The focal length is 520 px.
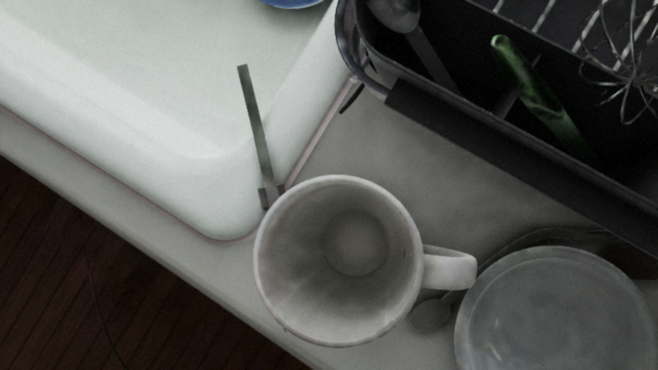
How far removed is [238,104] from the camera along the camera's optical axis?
2.112 ft

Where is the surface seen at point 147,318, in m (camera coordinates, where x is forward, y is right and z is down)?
(1.396, -0.482, 0.355)

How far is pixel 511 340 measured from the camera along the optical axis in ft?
1.346

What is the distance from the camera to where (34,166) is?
0.472m

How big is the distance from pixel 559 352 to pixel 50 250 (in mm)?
1397

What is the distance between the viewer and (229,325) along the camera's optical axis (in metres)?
1.368

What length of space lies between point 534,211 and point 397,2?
0.733 feet

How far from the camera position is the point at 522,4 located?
412 millimetres

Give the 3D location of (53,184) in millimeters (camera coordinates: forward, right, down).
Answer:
(471, -248, 0)

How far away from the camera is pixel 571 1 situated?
0.407 meters

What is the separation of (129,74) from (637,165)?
56.2 cm

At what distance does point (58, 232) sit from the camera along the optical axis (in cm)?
143.7

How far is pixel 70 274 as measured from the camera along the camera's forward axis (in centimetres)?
142.8

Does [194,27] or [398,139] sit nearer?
[398,139]

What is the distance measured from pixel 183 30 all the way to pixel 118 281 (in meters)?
0.958

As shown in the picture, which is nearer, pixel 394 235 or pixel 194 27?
pixel 394 235

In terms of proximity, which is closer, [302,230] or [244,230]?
[302,230]
